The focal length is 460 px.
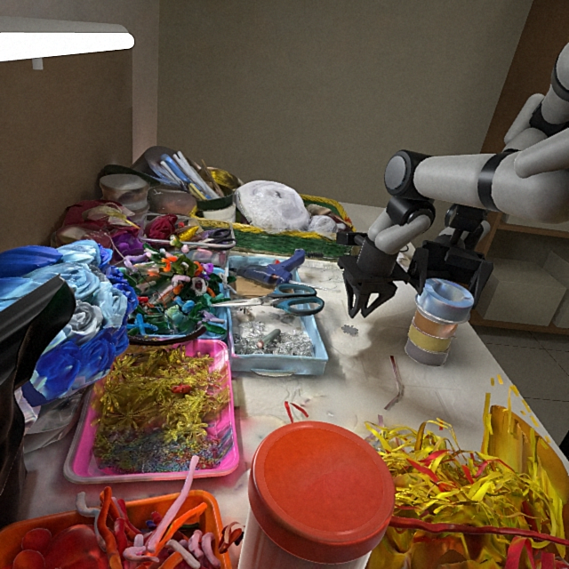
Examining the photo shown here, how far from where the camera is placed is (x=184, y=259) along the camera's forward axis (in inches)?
28.45

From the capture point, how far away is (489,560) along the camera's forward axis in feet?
1.231

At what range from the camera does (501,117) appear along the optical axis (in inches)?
80.02

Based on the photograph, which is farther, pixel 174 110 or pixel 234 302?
pixel 174 110

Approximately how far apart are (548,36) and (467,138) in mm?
507

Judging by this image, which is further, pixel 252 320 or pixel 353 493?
pixel 252 320

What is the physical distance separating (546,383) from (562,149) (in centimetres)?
196.8

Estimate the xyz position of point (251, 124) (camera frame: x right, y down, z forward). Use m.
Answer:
(-0.153, -0.731, 2.094)

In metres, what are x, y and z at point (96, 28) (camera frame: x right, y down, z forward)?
(-0.249, -0.339, 0.604)

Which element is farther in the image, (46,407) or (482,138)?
(482,138)

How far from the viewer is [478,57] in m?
2.002

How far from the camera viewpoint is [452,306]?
0.671 m

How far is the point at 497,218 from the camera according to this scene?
198.3cm

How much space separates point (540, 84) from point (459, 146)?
17.76 inches

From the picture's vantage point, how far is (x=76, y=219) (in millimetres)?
799

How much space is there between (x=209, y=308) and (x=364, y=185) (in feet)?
5.519

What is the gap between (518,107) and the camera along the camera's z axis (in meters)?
1.913

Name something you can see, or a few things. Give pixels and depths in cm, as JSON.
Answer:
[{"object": "red craft supplies", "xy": [92, 540], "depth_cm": 39.5}, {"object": "light blue ribbon roll", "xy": [456, 304], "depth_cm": 67.7}]
